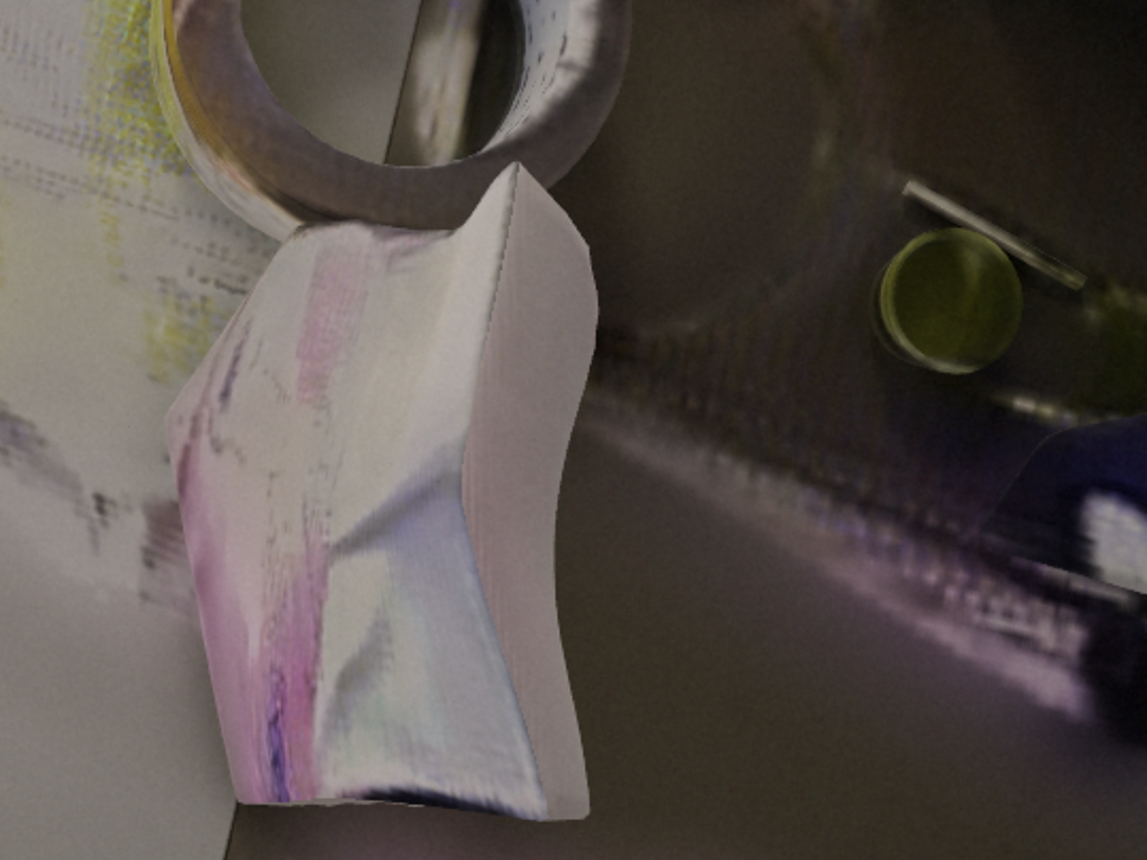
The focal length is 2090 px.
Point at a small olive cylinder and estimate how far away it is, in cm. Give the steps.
Pixel: (958, 303)
Edge pixels: (895, 357), (1001, 251)
Size in pixels = √((1001 − 895)² + (357 − 251)²) = 150 px
Actual size ≈ 3.8 cm
Depth = focal length × actual size ÷ size in pixels = 2090 × 3.8 ÷ 150 = 52.9 cm
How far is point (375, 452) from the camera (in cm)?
40.8
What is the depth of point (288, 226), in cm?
50.8
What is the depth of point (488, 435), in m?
0.37
